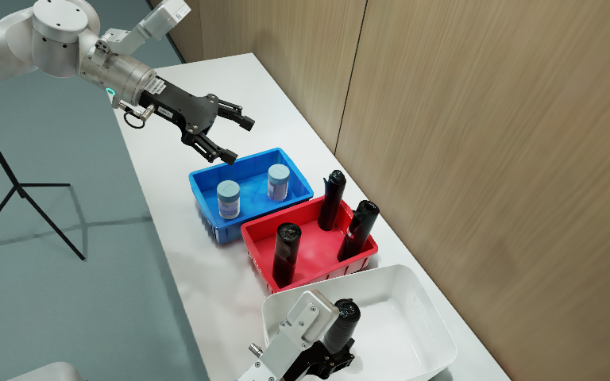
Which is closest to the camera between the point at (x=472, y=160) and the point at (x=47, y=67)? The point at (x=47, y=67).
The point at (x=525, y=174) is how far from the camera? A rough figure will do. 63 cm.
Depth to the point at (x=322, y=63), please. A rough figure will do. 107 cm.
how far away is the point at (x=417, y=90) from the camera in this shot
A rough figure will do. 79 cm.
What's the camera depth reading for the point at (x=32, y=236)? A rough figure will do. 162 cm.
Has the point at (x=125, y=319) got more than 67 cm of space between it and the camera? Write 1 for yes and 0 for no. 1
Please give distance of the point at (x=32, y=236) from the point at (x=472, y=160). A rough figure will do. 164 cm.
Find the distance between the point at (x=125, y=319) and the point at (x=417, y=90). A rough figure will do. 124 cm.
